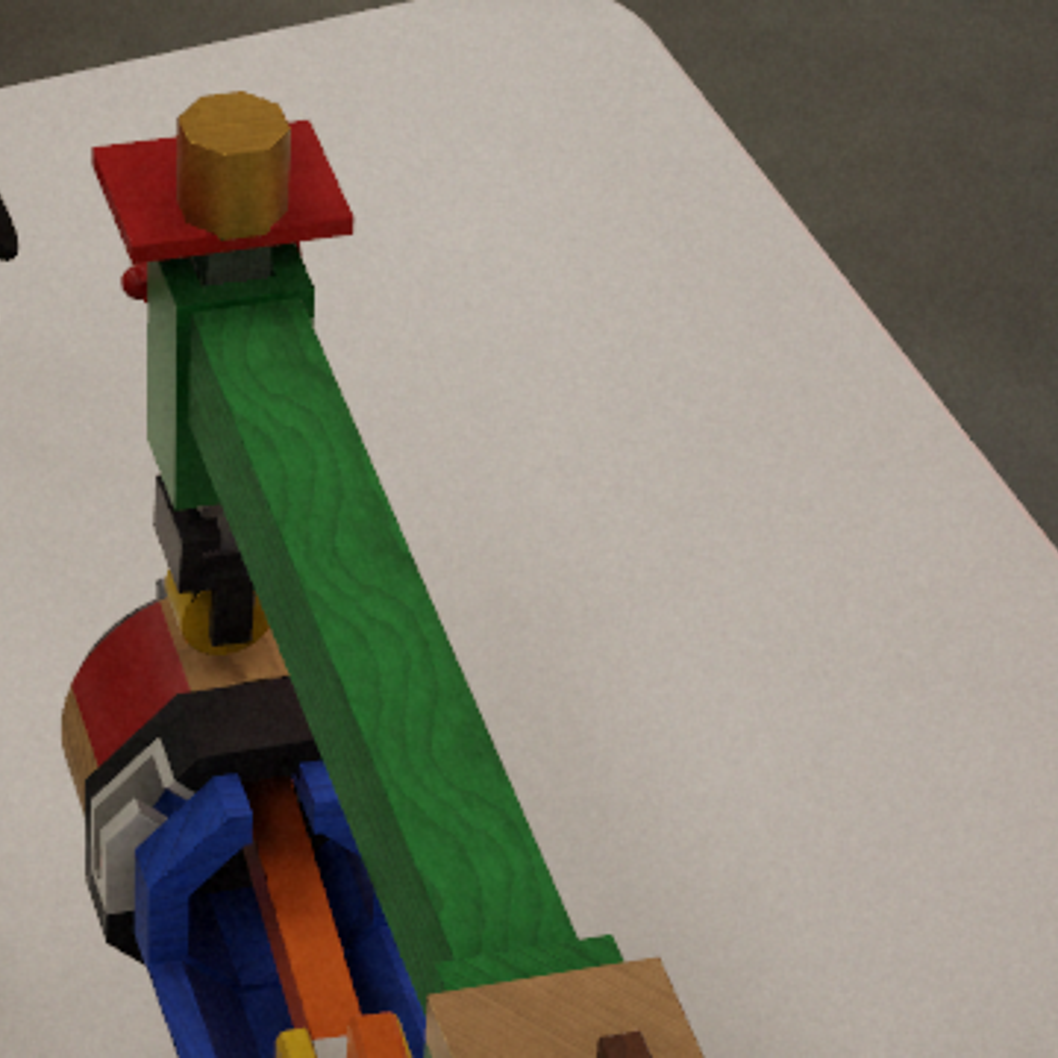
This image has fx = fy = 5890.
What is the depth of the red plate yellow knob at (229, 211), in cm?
131.2
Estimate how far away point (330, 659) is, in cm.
114.9
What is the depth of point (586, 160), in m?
1.701
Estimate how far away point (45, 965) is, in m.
1.437
